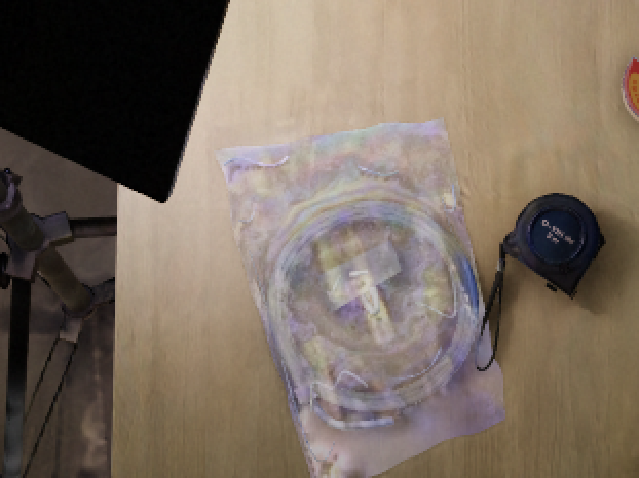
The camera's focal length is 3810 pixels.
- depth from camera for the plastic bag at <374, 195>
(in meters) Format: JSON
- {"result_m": 2.69}
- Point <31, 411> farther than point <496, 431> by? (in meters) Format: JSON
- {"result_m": 0.70}
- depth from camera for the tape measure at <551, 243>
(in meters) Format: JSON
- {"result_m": 2.66}
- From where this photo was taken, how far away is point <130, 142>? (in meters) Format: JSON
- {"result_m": 2.37}
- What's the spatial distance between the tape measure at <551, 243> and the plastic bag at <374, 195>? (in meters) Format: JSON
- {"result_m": 0.13}
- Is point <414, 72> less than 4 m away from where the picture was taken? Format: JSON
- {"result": true}
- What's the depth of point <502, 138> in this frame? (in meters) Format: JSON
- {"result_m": 2.70}
